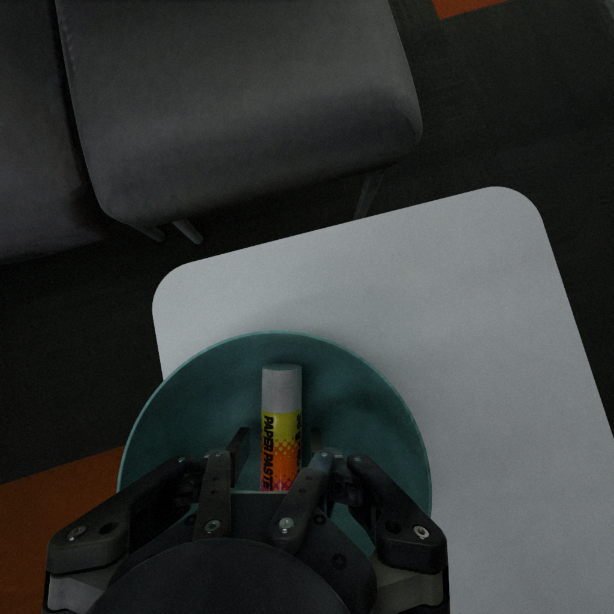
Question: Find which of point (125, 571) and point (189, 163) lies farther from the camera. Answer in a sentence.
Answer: For point (125, 571) versus point (189, 163), the deeper object is point (189, 163).

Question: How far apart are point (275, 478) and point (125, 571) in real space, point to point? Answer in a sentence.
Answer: Point (125, 571) lies at a distance from point (275, 478) of about 9.4 cm.

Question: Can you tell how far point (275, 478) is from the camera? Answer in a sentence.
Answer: Point (275, 478) lies at roughly 15.4 cm from the camera.

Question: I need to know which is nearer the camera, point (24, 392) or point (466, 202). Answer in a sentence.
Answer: Looking at point (24, 392) and point (466, 202), the camera sits closer to point (466, 202).

